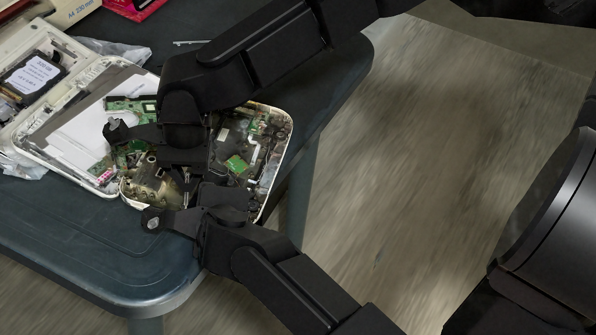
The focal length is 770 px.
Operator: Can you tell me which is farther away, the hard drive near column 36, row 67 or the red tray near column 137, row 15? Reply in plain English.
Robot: It would be the red tray.
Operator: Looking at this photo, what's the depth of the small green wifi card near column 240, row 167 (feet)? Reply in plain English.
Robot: About 3.9 ft from the camera.
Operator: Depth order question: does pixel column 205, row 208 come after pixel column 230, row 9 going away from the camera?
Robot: No.
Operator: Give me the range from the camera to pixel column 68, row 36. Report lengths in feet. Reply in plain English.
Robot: 4.4 ft from the camera.
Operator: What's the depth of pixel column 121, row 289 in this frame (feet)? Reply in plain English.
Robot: Maybe 3.4 ft.
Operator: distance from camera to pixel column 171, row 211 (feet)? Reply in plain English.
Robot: 3.4 ft.
